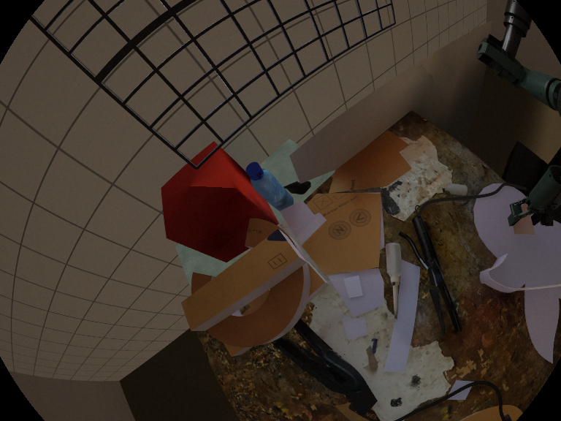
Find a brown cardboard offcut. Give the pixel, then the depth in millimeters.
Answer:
(383, 167), 554 millimeters

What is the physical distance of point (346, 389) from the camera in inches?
13.64

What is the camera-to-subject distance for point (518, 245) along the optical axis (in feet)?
0.995

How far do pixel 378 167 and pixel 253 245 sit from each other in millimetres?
399

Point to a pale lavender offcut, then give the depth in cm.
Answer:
(352, 331), 42.0 cm

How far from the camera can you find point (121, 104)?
264 millimetres

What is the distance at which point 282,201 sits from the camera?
63.5 cm

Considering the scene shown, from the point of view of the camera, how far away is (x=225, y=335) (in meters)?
0.432

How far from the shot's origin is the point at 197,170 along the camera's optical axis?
21.16 inches

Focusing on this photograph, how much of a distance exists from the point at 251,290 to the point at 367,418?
411mm

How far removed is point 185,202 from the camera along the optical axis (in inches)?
19.81

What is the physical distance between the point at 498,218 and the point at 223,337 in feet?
2.435

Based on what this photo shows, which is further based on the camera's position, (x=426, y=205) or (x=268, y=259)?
(x=426, y=205)

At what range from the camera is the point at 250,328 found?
41.9 centimetres

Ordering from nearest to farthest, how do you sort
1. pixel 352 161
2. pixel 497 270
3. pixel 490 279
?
1. pixel 490 279
2. pixel 497 270
3. pixel 352 161

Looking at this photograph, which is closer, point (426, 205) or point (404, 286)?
point (404, 286)

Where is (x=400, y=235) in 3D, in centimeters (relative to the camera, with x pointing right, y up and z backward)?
(28.0, -5.9, -45.2)

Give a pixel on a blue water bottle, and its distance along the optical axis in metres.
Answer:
[272, 195], 0.597 metres

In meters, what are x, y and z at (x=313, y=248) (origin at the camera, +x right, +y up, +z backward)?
(0.084, -0.097, -0.539)

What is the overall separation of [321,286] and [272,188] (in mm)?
282
